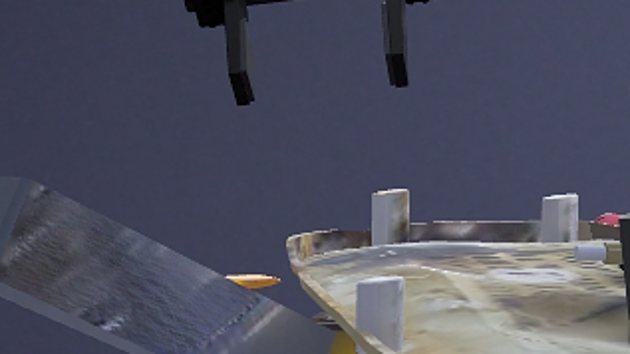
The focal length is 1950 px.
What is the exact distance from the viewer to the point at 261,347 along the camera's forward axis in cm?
68.6

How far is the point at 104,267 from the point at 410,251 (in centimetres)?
15.2

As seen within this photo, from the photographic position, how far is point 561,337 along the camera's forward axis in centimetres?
64.1

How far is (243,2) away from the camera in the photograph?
1.076 metres

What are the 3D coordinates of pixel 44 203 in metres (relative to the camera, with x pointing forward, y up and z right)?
(0.644, -0.009, -0.088)

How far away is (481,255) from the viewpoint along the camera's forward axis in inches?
30.02

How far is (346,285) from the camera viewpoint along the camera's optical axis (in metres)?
0.712

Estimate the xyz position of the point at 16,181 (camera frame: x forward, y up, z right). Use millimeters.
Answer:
(649, -2, -98)

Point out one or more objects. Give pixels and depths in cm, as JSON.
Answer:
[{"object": "grey multimeter", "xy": [185, 319], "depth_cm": 67.0}]

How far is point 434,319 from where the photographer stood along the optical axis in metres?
0.654

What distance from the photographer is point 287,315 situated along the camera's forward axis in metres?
0.694

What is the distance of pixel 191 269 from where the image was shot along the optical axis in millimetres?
673
